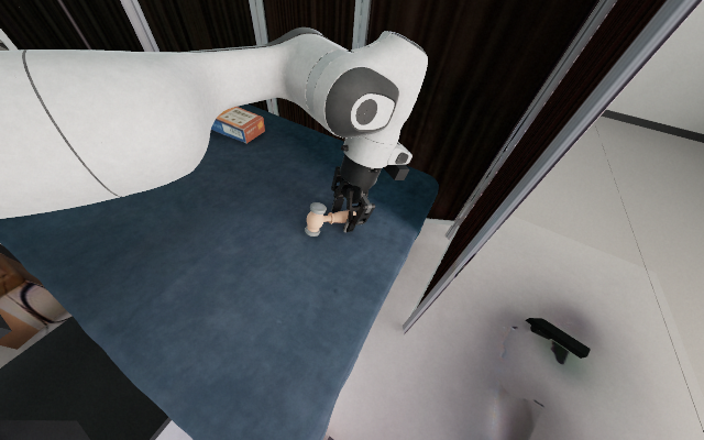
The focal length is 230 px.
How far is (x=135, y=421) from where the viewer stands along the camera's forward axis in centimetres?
69.6

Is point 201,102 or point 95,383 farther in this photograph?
point 95,383

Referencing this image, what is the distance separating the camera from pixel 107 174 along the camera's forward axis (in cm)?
17.4

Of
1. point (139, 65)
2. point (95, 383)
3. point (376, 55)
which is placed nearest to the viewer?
point (139, 65)

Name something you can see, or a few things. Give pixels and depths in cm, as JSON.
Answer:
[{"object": "hammer", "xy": [316, 222], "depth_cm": 47.3}]

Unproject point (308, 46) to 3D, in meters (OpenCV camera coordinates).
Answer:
(-0.055, -0.220, 0.296)

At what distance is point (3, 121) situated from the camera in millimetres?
137

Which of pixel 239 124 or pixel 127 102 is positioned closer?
pixel 127 102

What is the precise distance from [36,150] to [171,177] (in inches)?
2.91

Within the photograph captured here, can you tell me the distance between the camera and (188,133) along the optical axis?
20.3cm

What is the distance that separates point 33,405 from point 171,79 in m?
1.168

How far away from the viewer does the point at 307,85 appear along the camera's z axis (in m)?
0.290

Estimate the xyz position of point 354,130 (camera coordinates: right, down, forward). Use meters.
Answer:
(0.004, -0.115, 0.299)

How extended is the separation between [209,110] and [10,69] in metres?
0.127

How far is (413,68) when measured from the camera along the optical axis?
12.11 inches

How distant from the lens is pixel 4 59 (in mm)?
143

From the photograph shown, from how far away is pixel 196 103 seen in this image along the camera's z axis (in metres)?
0.215

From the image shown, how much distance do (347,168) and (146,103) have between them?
288mm
